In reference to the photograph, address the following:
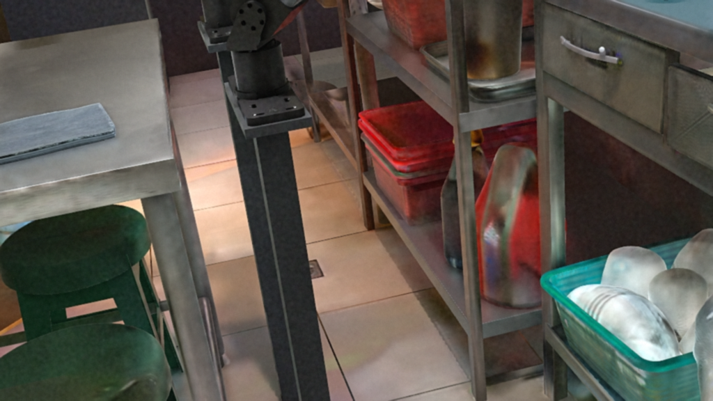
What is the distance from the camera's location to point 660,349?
1.332 m

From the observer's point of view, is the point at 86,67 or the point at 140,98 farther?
the point at 86,67

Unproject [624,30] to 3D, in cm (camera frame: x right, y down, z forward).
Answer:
(35.4, -22.4, 112.7)

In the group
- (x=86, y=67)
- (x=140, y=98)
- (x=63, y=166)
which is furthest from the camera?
(x=86, y=67)

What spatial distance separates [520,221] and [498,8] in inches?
15.62

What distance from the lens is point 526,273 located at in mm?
1641

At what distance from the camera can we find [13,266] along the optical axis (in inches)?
60.58

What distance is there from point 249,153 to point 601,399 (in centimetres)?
75.2

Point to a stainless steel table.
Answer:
[44,72]

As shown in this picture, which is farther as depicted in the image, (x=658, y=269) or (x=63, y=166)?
(x=658, y=269)

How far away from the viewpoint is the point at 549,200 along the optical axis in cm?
151.5

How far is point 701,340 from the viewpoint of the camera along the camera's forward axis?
1.165 meters

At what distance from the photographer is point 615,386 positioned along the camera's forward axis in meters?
1.416

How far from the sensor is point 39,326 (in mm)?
1576

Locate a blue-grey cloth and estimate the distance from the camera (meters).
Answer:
(53, 125), 1.048 meters

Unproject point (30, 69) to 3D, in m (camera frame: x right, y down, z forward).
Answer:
(-0.526, -0.212, 1.374)

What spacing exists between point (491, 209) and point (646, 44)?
0.597 metres

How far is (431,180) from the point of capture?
2008mm

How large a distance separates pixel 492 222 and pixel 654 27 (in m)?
0.651
